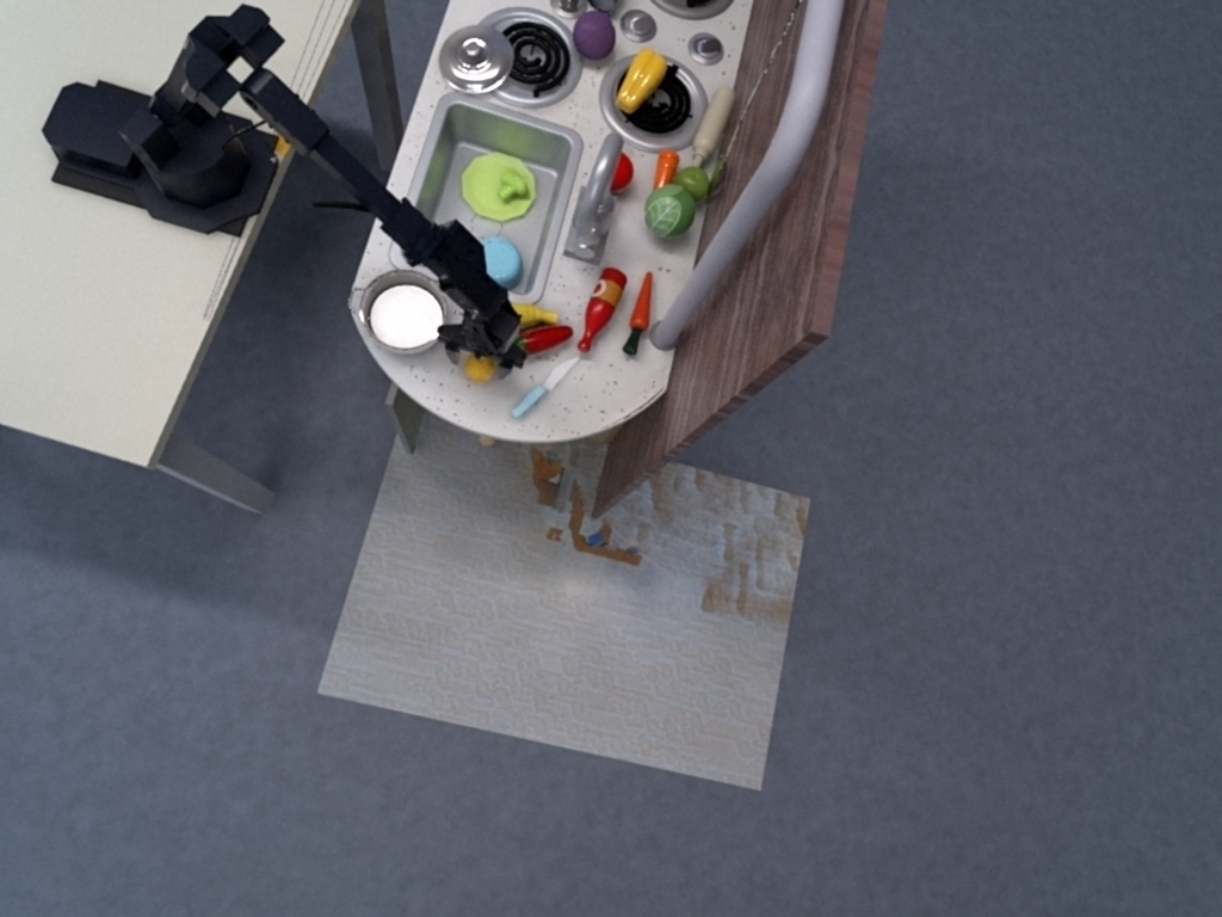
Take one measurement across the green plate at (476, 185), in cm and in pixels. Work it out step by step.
Real size ≈ 9.8 cm
Opposite edges: (463, 189), (534, 183)
Size in the image = √((534 - 463)² + (189 - 183)²) = 71 px
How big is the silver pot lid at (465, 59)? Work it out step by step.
Real size ≈ 9.7 cm
Opposite edges: (438, 59), (512, 59)
Size in the image = 512 - 438 = 74 px
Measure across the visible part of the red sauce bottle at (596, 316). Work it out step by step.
Real size ≈ 11.3 cm
Opposite edges: (581, 352), (618, 269)
Size in the image = √((618 - 581)² + (352 - 269)²) = 91 px
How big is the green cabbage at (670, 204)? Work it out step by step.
Real size ≈ 6.3 cm
Opposite edges: (670, 185), (670, 238)
Size in the image = 238 - 185 = 53 px
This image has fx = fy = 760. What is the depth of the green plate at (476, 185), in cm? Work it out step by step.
Distance = focal length × real size / size in the image = 760 × 9.8 / 71 = 104.9 cm
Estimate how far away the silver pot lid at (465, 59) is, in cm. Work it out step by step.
Distance = focal length × real size / size in the image = 760 × 9.7 / 74 = 99.6 cm
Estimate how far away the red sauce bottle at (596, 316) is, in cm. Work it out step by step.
Distance = focal length × real size / size in the image = 760 × 11.3 / 91 = 94.4 cm
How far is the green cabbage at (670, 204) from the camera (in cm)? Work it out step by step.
Distance = focal length × real size / size in the image = 760 × 6.3 / 53 = 90.3 cm
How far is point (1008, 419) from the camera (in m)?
1.625
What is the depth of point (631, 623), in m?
1.401
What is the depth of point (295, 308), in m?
1.410
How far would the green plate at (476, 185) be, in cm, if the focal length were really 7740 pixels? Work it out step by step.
Distance = focal length × real size / size in the image = 7740 × 9.8 / 71 = 1068.3 cm
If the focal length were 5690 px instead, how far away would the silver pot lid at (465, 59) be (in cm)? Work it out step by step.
Distance = focal length × real size / size in the image = 5690 × 9.7 / 74 = 745.9 cm
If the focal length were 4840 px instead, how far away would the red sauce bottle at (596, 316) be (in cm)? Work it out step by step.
Distance = focal length × real size / size in the image = 4840 × 11.3 / 91 = 601.0 cm
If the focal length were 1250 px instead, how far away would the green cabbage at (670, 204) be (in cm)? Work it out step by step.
Distance = focal length × real size / size in the image = 1250 × 6.3 / 53 = 148.6 cm
